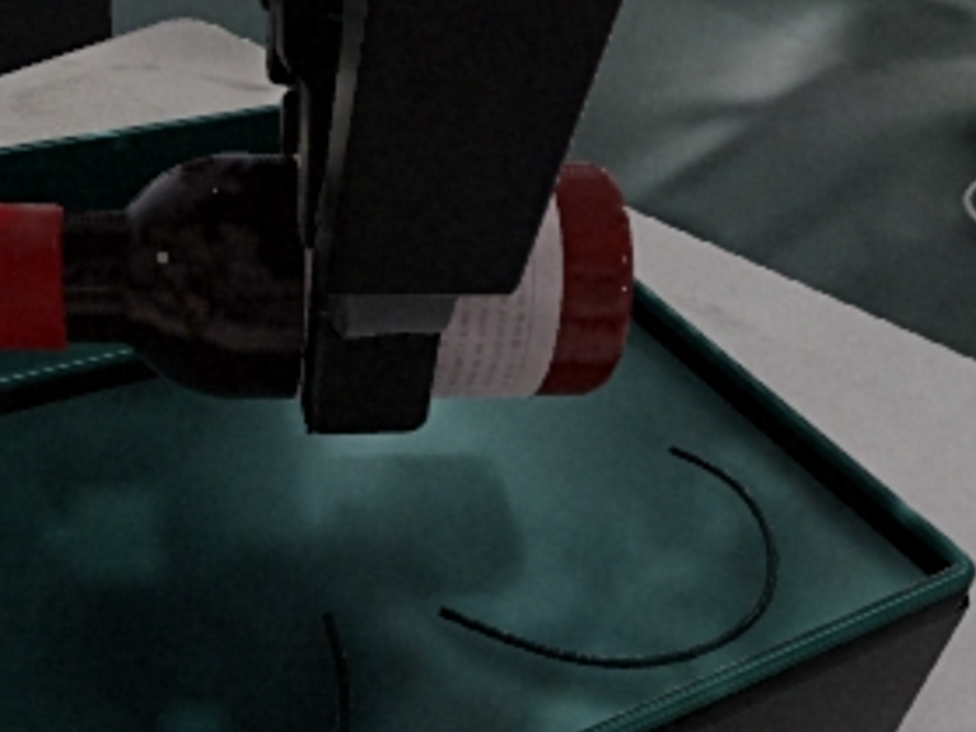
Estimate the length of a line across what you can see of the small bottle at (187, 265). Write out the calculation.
Real size ≈ 3.8 cm
Edge pixels: (187, 161), (187, 387)
Apparent size = 387 - 161 = 226 px
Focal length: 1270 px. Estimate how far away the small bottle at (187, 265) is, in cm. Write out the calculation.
Distance from the camera = focal length × real size / apparent size = 1270 × 3.8 / 226 = 21.4 cm
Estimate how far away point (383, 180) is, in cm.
15.0
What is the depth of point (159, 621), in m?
0.239
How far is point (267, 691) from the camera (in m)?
0.229
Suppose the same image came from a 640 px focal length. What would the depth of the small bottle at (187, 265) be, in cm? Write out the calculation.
Distance from the camera = focal length × real size / apparent size = 640 × 3.8 / 226 = 10.8 cm
